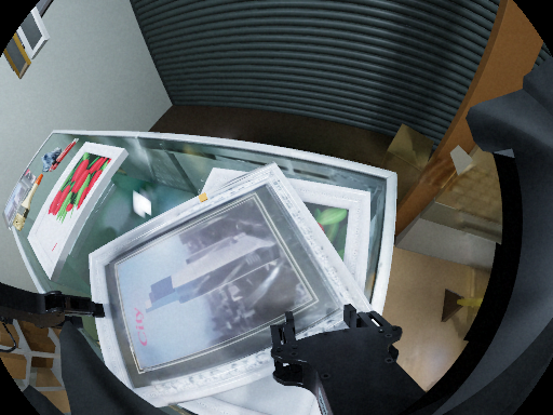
Estimate the distance between the camera and the blue denim rag at 49,157. I need it in centimetres. Leave out the unit. 46.6
Where along the depth axis is pixel 417,92, counting from the camera? I need it in centimetres. Leave out the unit. 133.1
Would pixel 481,78 be more than 30 centimeters from the camera in this shot? Yes
